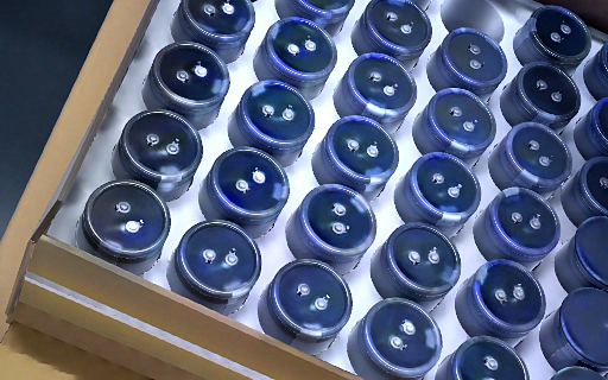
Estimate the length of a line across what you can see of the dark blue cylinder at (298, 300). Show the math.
Physical size ≈ 3.8 cm
Opposite edges: (270, 281), (341, 329)
Size in pixels = sqrt((341 - 270)^2 + (329 - 281)^2) = 86 px
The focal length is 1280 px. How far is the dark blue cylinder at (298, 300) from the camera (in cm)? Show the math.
Depth = focal length * physical size / size in pixels = 1280 * 3.8 / 86 = 56.6 cm
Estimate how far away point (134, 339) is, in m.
0.574
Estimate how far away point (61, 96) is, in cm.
108.6
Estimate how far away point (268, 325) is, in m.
0.566
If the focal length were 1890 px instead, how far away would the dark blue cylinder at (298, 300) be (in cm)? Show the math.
Depth = focal length * physical size / size in pixels = 1890 * 3.8 / 86 = 83.5 cm
